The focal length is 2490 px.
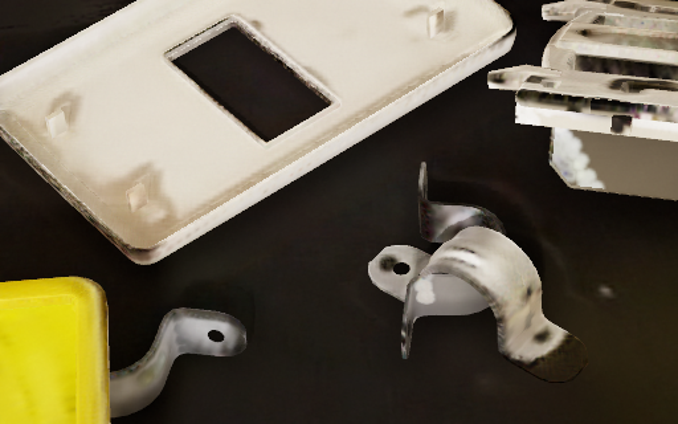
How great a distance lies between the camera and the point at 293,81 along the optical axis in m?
0.623

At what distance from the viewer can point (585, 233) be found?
581 mm

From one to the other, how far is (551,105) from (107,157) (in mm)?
129

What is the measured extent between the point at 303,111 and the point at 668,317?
0.360ft

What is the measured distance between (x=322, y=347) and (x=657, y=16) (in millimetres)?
121

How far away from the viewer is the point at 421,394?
550 millimetres

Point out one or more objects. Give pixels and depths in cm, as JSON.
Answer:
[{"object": "cream cover plate", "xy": [168, 195], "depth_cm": 59.4}, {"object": "loose metal clamps", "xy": [530, 338], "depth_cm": 55.8}, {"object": "loose clamp", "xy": [166, 346], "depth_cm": 55.1}]

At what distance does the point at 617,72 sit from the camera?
0.563 meters

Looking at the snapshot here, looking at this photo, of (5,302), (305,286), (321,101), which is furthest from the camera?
(321,101)

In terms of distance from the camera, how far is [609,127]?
524mm

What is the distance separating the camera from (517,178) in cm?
59.5

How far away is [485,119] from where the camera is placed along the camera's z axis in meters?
0.609

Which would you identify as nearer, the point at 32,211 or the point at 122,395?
the point at 122,395

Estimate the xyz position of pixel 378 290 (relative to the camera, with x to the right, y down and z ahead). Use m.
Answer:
(0.009, 0.018, 0.572)

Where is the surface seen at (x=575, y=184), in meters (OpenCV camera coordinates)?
(0.055, -0.006, 0.576)

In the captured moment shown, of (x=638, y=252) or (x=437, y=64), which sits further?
(x=437, y=64)

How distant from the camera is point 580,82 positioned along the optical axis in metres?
0.536

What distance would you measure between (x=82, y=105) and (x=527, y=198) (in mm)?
114
